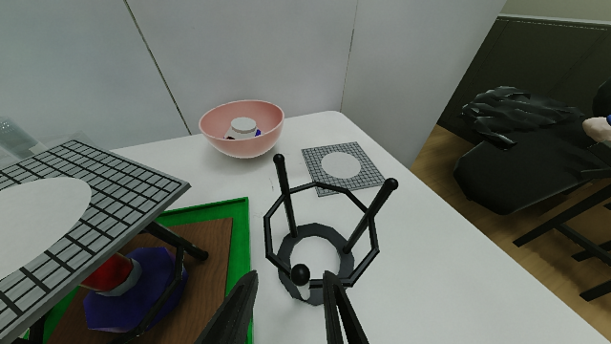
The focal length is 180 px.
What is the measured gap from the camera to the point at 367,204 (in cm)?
28.6

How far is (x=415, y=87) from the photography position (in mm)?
556

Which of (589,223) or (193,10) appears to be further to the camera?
(589,223)

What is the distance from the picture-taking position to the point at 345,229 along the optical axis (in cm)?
25.4

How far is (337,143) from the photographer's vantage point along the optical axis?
1.314 feet

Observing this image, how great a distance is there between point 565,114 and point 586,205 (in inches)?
26.60

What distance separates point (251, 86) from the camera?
0.40 m

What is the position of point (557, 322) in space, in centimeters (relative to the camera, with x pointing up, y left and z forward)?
(-15.3, -25.6, 18.4)

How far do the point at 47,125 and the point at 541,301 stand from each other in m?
0.75

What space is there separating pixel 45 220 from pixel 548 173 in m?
1.29

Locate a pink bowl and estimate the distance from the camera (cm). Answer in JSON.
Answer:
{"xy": [209, 124], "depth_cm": 34.3}

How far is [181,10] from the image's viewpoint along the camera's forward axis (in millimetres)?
288

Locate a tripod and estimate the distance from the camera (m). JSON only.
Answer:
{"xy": [298, 276], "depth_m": 0.092}

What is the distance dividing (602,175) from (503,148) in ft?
0.89

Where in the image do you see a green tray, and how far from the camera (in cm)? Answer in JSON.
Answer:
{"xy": [243, 247], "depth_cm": 23.0}

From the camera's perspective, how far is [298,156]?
368 millimetres

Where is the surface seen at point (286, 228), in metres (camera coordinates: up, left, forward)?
(-0.079, 0.026, 0.253)

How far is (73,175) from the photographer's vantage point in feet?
0.39

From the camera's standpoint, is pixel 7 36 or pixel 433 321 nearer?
pixel 433 321

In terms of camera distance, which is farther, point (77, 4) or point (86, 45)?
point (86, 45)
